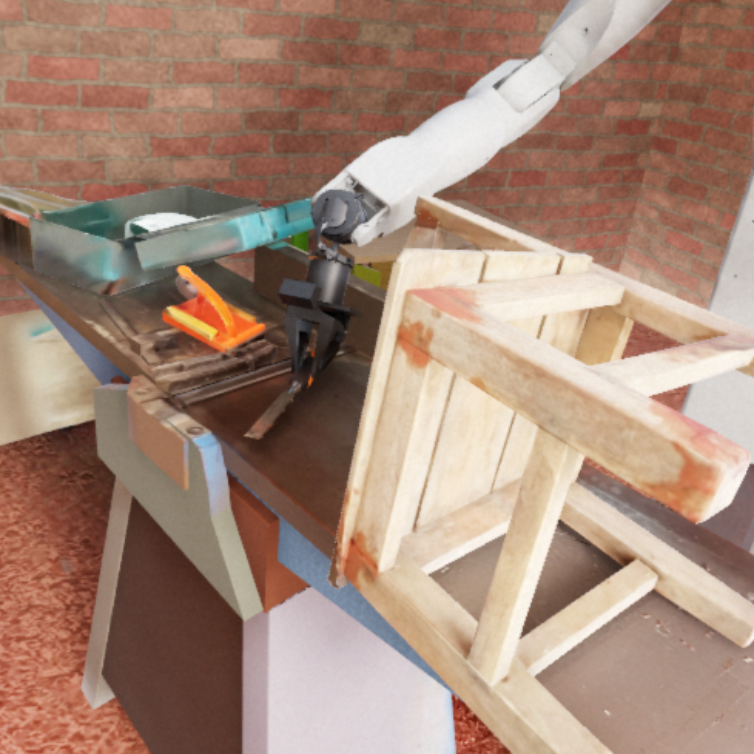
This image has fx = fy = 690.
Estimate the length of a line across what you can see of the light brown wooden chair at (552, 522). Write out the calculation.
Actual size ≈ 37.6 cm
Edge pixels: (471, 708), (655, 288)
Size in pixels = √((655 - 471)² + (708 - 288)²) = 459 px
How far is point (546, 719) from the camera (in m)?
0.468
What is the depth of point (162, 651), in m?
1.079
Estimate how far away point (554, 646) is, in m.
0.547
